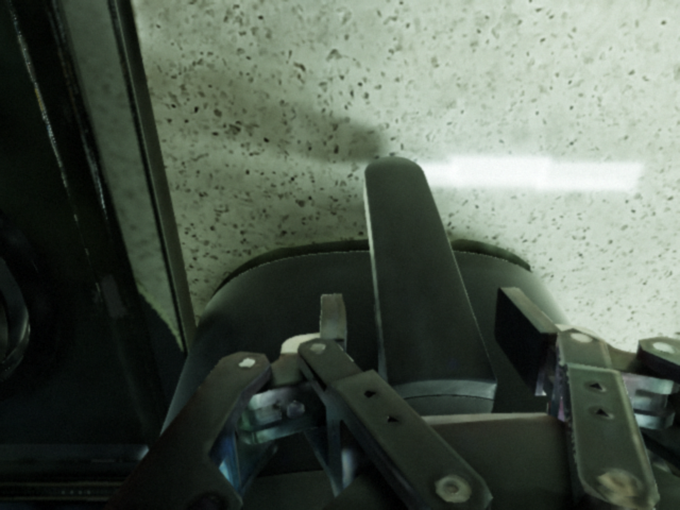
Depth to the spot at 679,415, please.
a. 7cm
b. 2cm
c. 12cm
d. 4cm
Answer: c
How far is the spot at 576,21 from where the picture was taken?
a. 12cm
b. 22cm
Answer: b
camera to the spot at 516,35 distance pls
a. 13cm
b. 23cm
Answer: b
